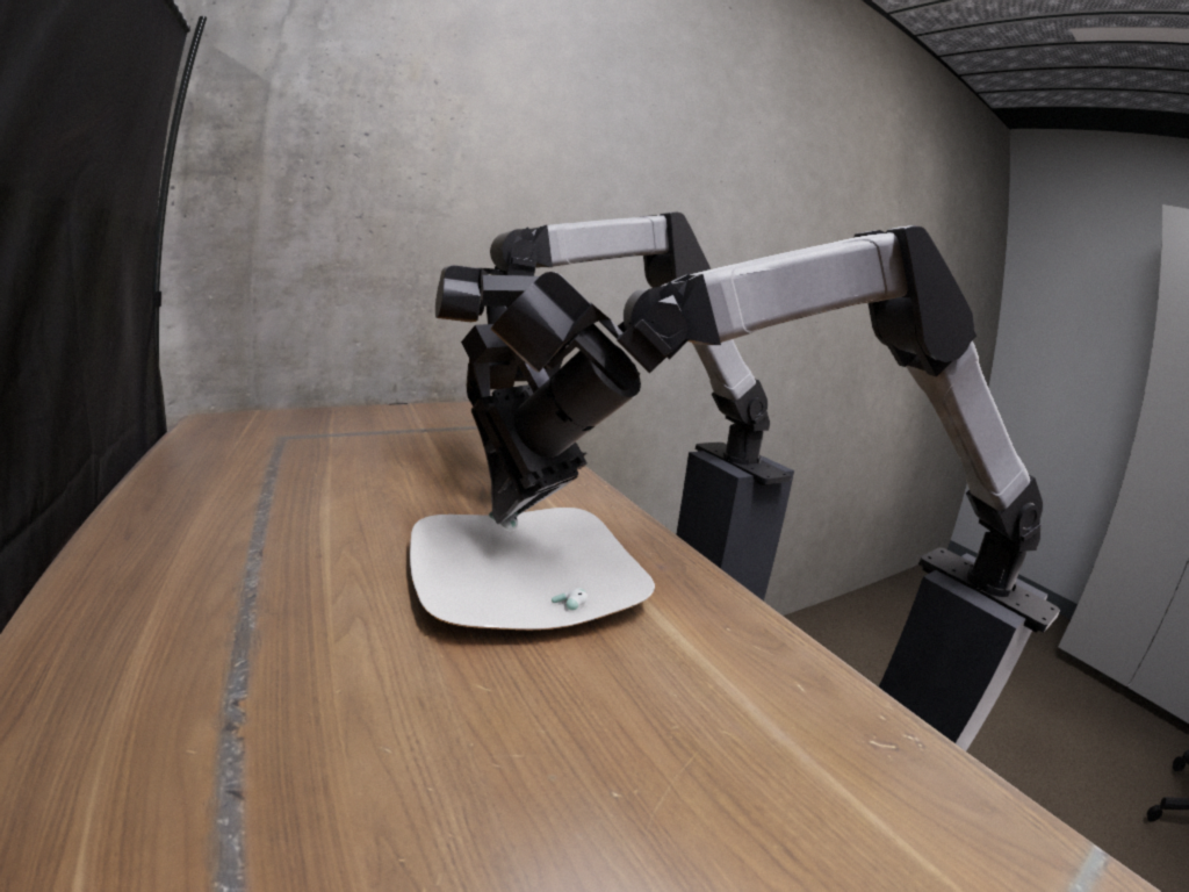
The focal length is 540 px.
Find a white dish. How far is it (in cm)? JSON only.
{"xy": [499, 570], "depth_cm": 50.0}
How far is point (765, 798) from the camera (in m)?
0.267
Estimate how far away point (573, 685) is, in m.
0.364
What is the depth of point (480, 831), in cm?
23.5
